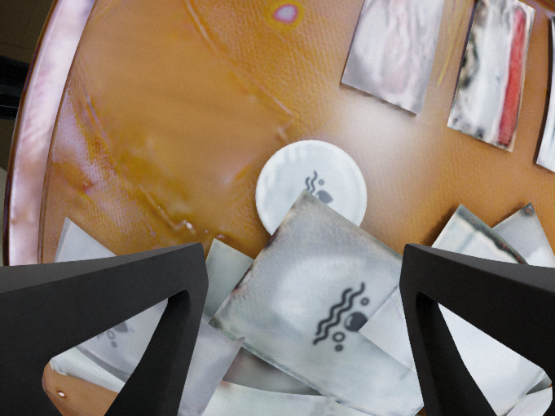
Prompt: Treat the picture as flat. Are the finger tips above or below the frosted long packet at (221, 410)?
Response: above

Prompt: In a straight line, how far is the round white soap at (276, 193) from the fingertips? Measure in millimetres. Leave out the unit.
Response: 43

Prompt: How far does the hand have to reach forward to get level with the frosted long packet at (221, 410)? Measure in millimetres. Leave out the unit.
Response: 15

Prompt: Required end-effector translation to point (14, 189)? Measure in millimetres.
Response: 144 to the left, 8 up and 31 forward

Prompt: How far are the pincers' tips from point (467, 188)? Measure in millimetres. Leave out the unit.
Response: 84

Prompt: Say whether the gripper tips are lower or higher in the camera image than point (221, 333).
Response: higher

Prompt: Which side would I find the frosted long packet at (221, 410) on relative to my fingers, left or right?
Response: left

